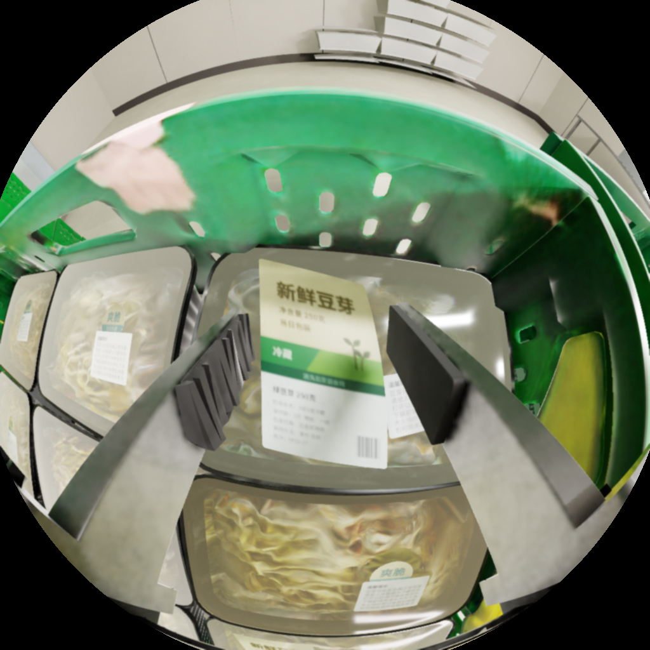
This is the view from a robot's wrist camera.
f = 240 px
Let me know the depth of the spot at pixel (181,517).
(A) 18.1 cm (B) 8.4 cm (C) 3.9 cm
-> B
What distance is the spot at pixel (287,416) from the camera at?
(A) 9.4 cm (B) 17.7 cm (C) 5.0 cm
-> A
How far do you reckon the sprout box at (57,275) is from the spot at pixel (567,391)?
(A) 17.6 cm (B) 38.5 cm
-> B
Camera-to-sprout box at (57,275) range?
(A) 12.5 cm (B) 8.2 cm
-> A
